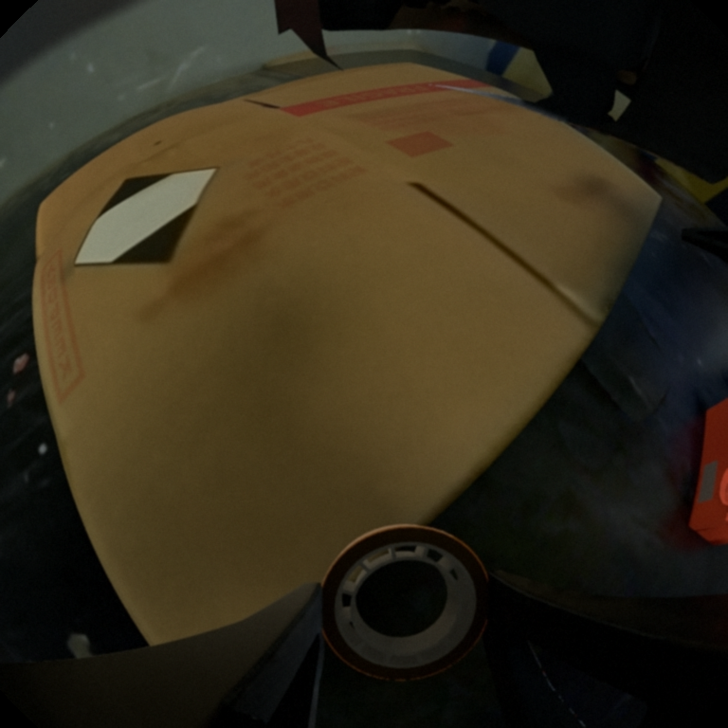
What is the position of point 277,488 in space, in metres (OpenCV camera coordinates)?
(-0.036, 0.051, 0.129)

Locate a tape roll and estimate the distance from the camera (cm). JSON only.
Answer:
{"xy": [373, 654], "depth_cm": 6.2}

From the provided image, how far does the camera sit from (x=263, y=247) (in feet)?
0.578

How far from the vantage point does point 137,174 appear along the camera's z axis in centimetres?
21.8

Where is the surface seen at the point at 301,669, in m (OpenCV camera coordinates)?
(-0.013, 0.065, 0.050)

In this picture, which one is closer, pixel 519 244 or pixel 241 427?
pixel 241 427

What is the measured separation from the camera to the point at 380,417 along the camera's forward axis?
0.140m

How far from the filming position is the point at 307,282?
0.166 metres

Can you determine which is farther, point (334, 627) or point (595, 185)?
point (595, 185)

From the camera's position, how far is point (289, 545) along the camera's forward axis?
0.120 meters

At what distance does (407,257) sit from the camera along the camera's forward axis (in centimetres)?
17.3

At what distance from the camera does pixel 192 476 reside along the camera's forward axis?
131 mm

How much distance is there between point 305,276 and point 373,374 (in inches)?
2.52

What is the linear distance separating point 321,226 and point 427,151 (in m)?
0.123

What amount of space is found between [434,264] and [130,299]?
7.01 inches

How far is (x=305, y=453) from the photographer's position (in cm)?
13.5

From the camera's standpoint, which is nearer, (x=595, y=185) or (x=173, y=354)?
(x=173, y=354)

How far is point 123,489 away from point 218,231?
156 mm
